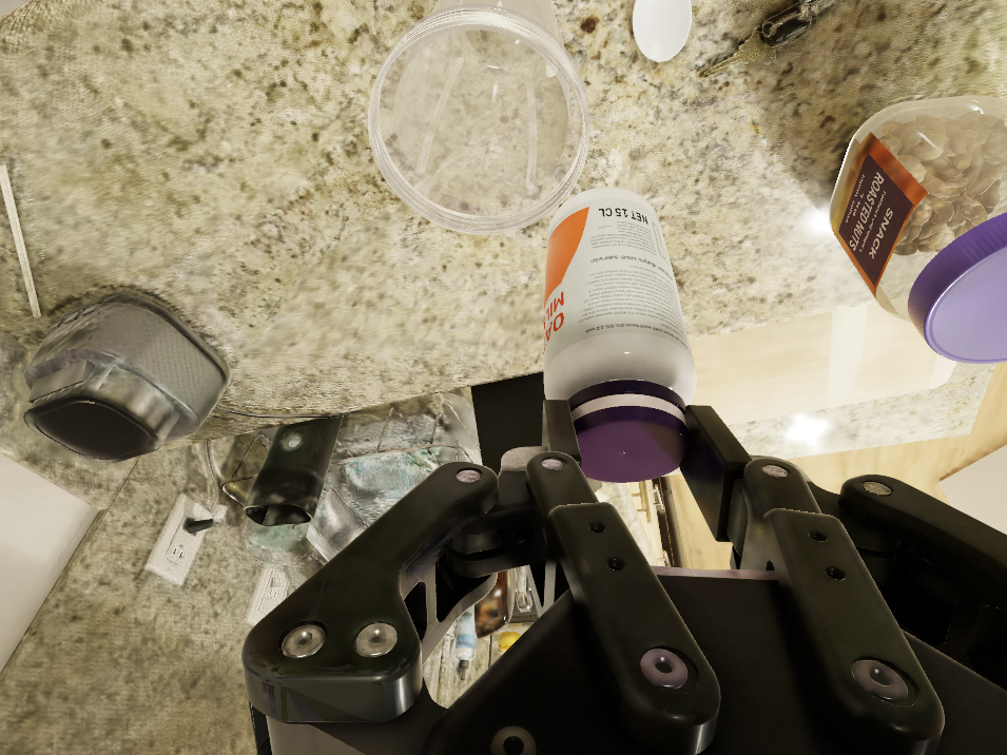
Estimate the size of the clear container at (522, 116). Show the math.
Real size ≈ 10.9 cm
Opposite edges: (432, 9), (524, 227)
Size in the image = √((524 − 432)² + (227 − 9)²) = 237 px
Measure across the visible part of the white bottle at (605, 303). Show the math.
Real size ≈ 4.6 cm
Opposite edges: (544, 303), (680, 305)
Size in the image = √((680 − 544)² + (305 − 303)²) = 136 px
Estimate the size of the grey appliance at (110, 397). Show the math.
Real size ≈ 18.7 cm
Opposite edges: (73, 454), (168, 311)
Size in the image = √((168 − 73)² + (454 − 311)²) = 172 px
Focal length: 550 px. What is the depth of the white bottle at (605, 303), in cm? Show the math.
Depth = focal length × real size / size in the image = 550 × 4.6 / 136 = 18.6 cm
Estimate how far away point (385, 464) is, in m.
0.88
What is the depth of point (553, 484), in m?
0.11
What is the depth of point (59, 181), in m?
0.51
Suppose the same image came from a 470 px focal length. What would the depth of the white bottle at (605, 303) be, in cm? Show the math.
Depth = focal length × real size / size in the image = 470 × 4.6 / 136 = 15.9 cm
